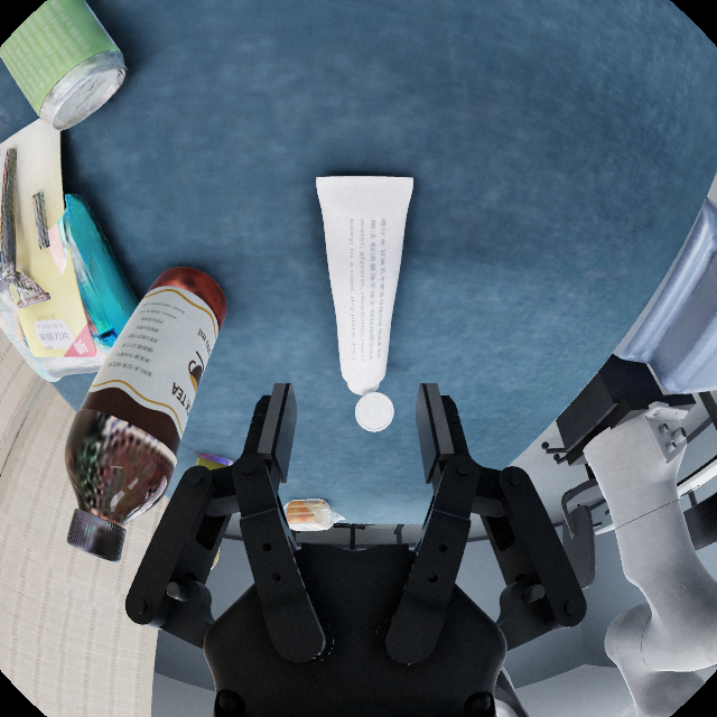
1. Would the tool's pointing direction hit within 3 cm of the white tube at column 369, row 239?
no
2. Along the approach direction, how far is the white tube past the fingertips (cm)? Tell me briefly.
Approximately 8.5 cm.
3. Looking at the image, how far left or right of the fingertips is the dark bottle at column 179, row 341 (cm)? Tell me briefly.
Just about 10.3 cm to the left.
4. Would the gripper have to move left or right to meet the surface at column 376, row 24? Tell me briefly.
Right.
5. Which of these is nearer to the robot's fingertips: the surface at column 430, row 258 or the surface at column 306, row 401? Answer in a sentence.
The surface at column 430, row 258, it's closer.
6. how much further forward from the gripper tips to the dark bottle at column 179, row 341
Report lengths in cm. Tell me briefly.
Around 4.4 cm to go.
